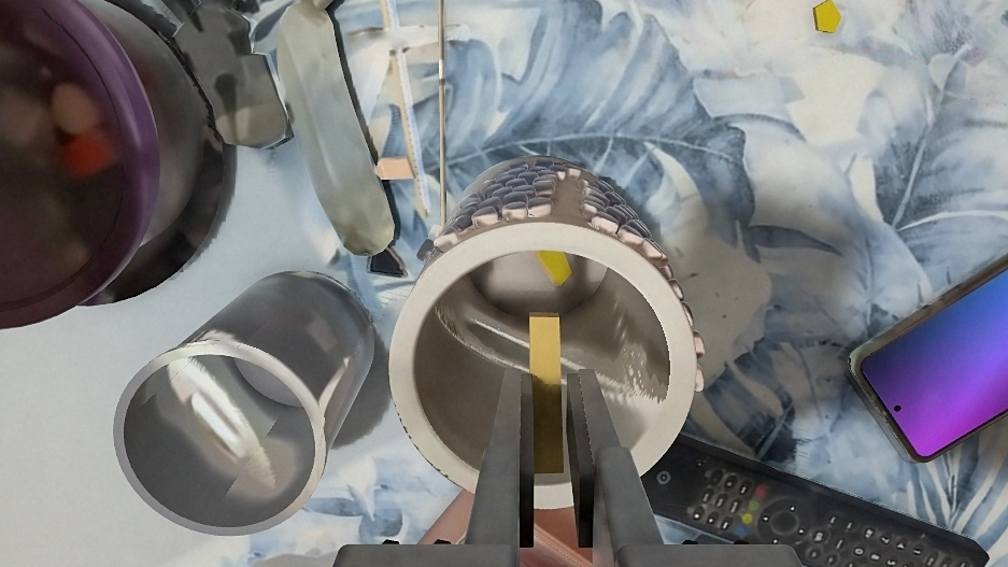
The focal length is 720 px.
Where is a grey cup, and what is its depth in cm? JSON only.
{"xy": [269, 437], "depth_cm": 34.9}
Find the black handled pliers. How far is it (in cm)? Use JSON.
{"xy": [223, 45], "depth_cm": 33.1}
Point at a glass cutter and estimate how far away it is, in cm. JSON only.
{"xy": [334, 183], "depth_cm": 33.0}
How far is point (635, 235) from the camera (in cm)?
20.7
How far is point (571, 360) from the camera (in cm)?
30.7
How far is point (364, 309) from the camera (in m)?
0.37
